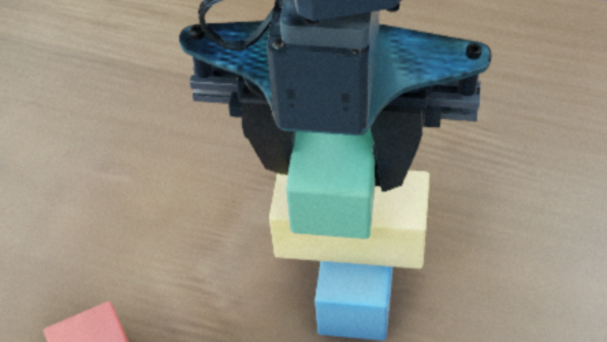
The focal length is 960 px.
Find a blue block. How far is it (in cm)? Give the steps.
Position in the image: (362, 298)
Edge pixels: (315, 297), (389, 303)
Apparent span = √((389 − 315)² + (303 − 297)²) = 74 px
Actual span ≈ 3.0 cm
Depth = focal length × actual span ÷ apparent span = 960 × 3.0 ÷ 74 = 38.9 cm
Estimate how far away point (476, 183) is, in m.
0.455
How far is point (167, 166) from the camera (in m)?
0.471
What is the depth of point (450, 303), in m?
0.418
